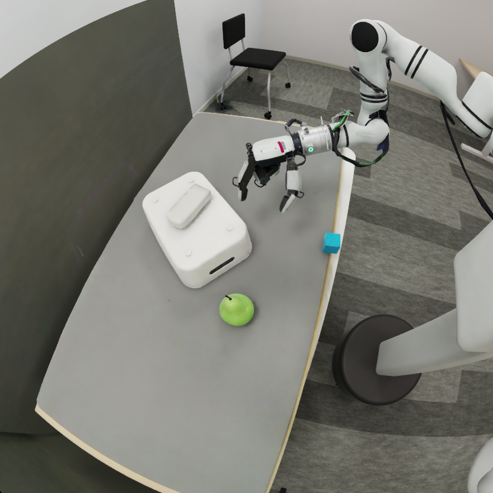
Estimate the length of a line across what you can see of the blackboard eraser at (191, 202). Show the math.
Actual size ≈ 11.9 cm
Edge pixels: (171, 225), (205, 188)
Size in the image = sqrt((205 - 171)^2 + (225 - 188)^2) = 50 px
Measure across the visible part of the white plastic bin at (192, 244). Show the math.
Actual size ≈ 19.0 cm
Edge pixels: (162, 248), (229, 205)
Size in the image = sqrt((229 - 162)^2 + (248 - 205)^2) = 80 px
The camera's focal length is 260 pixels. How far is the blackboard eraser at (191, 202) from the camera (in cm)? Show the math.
Depth = focal length * actual size / size in the image = 260 * 11.9 / 50 = 61.9 cm
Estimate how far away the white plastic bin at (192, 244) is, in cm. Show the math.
Depth = focal length * actual size / size in the image = 260 * 19.0 / 80 = 61.8 cm
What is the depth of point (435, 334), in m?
0.60
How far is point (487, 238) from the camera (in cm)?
31.2
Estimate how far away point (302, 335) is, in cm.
52.9
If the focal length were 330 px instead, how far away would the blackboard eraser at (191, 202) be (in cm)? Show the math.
Depth = focal length * actual size / size in the image = 330 * 11.9 / 50 = 78.5 cm
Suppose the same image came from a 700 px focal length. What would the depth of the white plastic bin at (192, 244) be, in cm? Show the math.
Depth = focal length * actual size / size in the image = 700 * 19.0 / 80 = 166.2 cm
